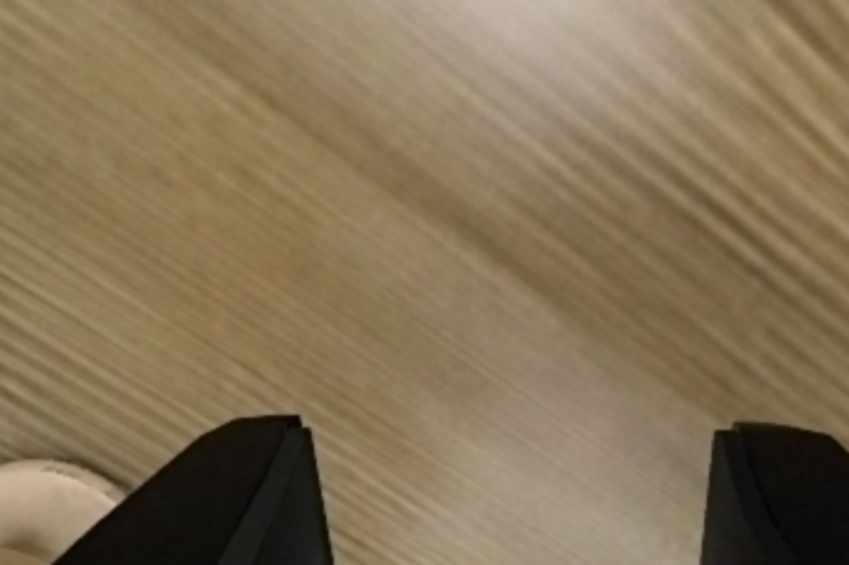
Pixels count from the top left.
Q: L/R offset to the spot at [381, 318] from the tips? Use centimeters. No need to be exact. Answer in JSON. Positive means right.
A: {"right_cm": -3}
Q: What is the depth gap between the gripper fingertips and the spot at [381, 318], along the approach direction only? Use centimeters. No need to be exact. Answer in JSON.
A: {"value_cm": 8}
